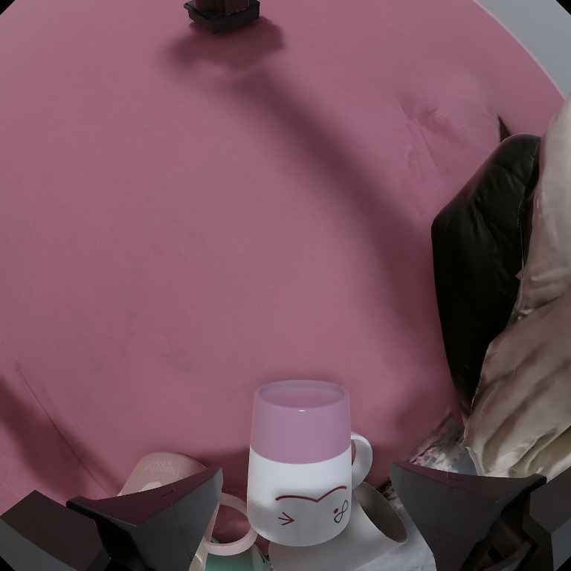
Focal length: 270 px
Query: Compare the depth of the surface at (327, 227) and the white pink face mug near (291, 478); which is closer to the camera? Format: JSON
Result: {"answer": "white pink face mug near (291, 478)"}
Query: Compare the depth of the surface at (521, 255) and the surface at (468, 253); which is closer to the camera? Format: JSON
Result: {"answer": "surface at (521, 255)"}
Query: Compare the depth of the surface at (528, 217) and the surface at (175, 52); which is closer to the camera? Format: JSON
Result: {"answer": "surface at (528, 217)"}
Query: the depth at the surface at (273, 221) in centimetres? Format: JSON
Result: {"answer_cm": 19.8}
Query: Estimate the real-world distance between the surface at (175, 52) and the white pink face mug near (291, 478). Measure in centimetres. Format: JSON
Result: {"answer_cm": 38.5}
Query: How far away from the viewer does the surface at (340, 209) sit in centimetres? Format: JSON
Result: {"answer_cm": 19.9}
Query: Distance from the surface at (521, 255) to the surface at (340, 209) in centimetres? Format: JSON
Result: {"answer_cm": 14.7}
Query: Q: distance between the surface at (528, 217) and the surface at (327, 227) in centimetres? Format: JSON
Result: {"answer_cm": 15.8}
